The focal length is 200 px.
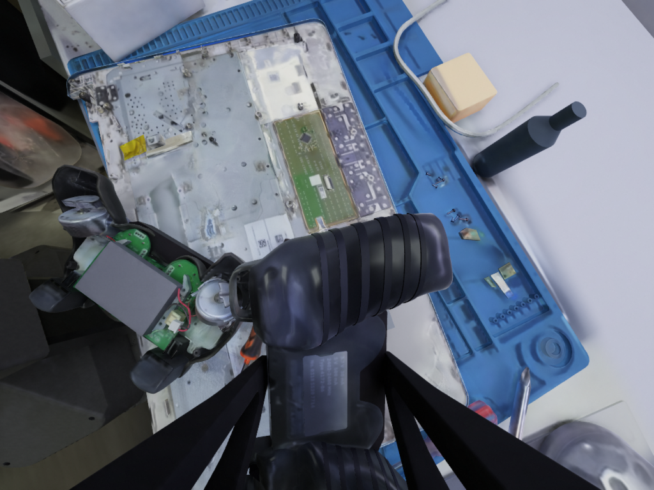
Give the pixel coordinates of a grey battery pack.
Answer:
(121, 293)

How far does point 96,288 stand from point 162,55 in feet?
0.705

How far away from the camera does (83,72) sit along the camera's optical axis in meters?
0.189

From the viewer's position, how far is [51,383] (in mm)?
430

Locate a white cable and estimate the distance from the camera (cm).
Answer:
(477,134), 18.8 cm

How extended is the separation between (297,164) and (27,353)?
463 millimetres

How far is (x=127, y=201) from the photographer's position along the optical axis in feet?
0.569

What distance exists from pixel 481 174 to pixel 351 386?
0.213 m

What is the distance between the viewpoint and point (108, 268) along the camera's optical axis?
0.129 meters

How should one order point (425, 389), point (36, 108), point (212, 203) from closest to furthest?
1. point (425, 389)
2. point (212, 203)
3. point (36, 108)

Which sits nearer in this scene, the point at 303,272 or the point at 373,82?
the point at 303,272

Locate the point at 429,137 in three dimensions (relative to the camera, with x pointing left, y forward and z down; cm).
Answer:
(-10.0, 19.9, -10.5)

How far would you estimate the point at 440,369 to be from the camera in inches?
6.28

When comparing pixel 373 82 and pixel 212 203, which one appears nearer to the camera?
pixel 212 203

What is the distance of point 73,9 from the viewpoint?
15.7cm

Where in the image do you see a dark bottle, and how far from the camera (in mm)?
(485, 163), 184 mm

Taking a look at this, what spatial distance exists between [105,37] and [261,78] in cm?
13.3

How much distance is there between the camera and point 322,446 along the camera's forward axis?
9.0 cm

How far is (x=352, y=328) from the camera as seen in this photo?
0.089 metres

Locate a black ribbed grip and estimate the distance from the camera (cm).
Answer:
[325,282], 7.4 cm

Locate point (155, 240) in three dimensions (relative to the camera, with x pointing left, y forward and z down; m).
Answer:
(0.120, 0.144, -0.003)
